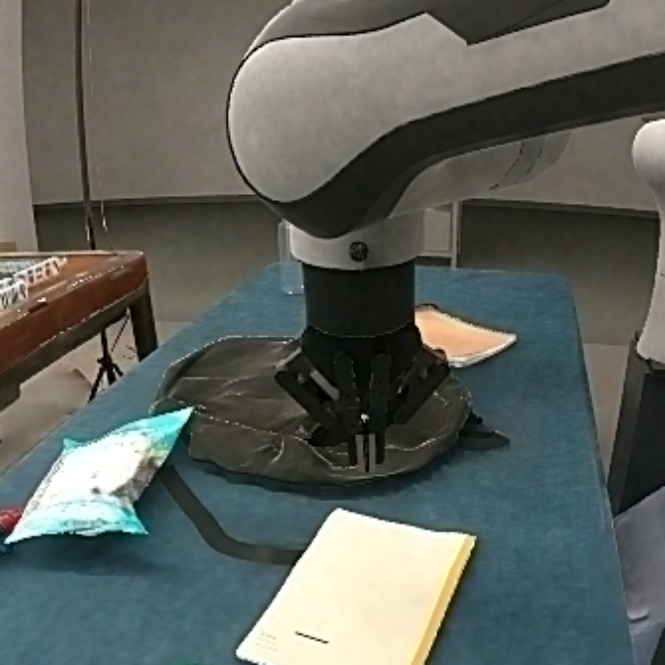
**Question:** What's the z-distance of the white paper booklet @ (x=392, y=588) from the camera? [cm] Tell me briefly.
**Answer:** About 51.6 cm from the camera.

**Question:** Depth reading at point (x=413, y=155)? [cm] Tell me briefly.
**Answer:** Roughly 20.6 cm from the viewpoint.

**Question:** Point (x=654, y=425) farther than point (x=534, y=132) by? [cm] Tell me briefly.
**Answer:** About 74.3 cm further away.

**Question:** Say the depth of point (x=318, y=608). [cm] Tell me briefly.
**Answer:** Somewhere near 50.0 cm.

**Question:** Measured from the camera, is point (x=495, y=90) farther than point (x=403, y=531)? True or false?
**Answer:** False

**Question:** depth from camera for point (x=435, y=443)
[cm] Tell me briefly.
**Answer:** About 69.1 cm.

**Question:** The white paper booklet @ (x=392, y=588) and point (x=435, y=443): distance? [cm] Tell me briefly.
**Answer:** roughly 21.1 cm

